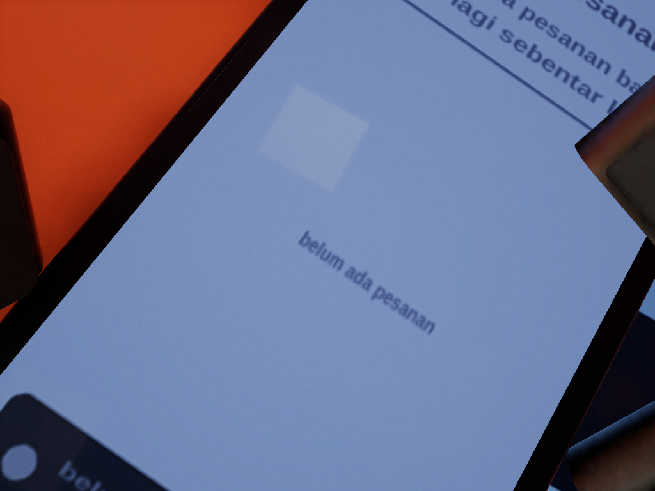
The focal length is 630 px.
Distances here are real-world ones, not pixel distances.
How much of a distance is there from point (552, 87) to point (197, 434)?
0.253 ft

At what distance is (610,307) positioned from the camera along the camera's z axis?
97 mm

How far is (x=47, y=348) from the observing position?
8.3 cm

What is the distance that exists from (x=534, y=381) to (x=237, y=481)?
1.75 inches

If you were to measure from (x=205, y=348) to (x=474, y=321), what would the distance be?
3.9 centimetres

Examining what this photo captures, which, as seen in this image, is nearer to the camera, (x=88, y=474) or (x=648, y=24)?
(x=88, y=474)

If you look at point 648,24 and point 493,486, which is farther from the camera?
point 648,24

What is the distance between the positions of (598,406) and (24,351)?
0.10 metres

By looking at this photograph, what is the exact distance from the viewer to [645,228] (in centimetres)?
7.0

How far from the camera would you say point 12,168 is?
0.242 ft

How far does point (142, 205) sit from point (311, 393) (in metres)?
0.04

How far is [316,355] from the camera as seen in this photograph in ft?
0.29

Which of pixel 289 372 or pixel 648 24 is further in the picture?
pixel 648 24

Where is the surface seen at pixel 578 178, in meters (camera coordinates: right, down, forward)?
(0.040, -0.011, 0.101)

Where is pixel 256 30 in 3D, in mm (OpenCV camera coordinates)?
(-11, -33, 98)

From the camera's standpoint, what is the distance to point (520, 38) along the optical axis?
105 mm

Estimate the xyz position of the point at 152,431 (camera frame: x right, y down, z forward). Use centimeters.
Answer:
(-2.3, 2.4, 8.2)

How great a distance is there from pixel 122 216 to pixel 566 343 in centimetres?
6.7

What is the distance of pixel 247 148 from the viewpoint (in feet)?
0.31

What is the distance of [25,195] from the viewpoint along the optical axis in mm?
82

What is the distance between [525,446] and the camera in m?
0.09
